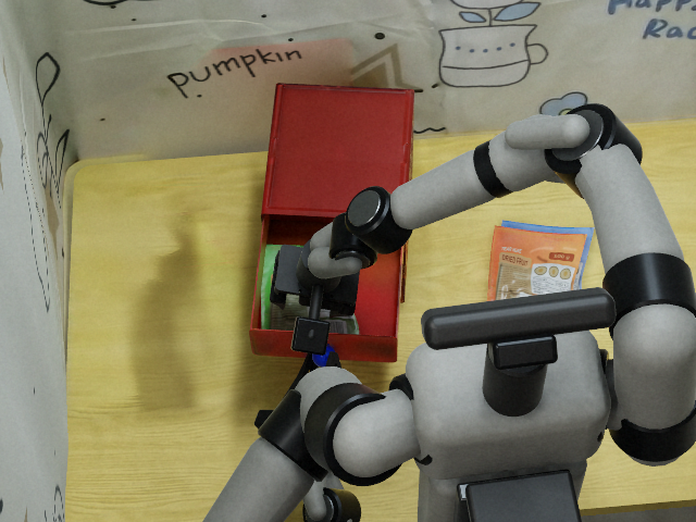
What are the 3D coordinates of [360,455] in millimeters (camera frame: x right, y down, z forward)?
(12, 192, 1649)

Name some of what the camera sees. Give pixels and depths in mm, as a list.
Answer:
- blue food package [588, 232]: 2396 mm

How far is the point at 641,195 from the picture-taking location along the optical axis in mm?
1674

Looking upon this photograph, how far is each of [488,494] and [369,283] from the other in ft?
1.85

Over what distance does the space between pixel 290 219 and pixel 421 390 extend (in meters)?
0.63

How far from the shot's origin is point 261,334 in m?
2.09

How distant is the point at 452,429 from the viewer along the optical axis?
5.373 ft

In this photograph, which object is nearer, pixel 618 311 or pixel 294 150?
pixel 618 311

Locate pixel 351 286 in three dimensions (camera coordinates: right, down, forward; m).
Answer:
(0.005, 0.032, 2.068)

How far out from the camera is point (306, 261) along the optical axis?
6.635ft

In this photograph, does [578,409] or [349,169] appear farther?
[349,169]

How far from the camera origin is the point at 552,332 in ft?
5.05

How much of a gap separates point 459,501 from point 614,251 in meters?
0.31

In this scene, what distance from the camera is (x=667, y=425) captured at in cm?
166.2

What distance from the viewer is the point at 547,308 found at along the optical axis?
5.028 feet

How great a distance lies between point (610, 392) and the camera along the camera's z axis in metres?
1.68

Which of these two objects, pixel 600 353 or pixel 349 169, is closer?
pixel 600 353

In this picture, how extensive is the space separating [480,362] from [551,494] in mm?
153
